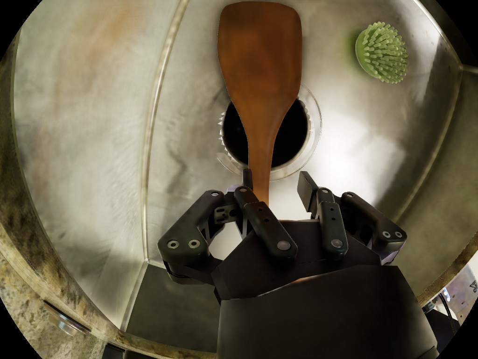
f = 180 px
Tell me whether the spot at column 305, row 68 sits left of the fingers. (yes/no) No
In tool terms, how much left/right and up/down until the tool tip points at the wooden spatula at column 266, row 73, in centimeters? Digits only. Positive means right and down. -1.0, -9.5
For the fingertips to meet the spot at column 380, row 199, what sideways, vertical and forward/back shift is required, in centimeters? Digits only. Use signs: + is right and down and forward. +17.5, +4.7, +3.0
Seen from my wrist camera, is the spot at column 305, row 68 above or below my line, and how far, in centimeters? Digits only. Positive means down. -10.5
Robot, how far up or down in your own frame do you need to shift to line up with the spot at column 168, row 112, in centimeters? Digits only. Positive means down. -6.2
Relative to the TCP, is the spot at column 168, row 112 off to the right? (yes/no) No
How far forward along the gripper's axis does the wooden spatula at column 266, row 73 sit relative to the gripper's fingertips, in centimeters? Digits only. 1.3
